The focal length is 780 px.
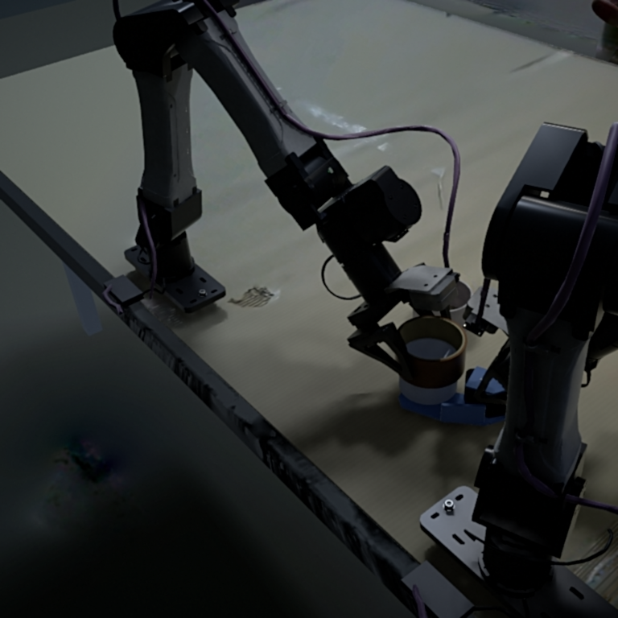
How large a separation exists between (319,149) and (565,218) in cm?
46.3

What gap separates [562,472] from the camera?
635 mm

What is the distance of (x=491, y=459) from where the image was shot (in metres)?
0.70

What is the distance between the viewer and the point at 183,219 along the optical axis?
1081 mm

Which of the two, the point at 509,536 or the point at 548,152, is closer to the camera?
the point at 548,152

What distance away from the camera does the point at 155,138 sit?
99.9 centimetres

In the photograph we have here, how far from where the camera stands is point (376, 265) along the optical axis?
91.5 centimetres

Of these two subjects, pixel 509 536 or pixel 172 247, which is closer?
pixel 509 536

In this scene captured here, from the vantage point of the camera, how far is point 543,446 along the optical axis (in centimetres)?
61.9

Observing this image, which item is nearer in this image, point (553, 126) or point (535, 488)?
point (553, 126)

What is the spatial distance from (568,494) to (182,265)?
0.67 meters

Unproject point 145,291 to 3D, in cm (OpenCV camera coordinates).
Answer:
(-24.1, -2.5, 115.6)

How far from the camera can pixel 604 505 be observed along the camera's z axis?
0.65m

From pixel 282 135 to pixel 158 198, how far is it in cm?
24.7

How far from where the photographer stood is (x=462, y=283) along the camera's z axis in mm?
1083

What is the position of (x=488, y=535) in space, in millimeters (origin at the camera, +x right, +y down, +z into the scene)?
(163, 206, 712)

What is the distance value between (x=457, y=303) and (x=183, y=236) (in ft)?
1.32
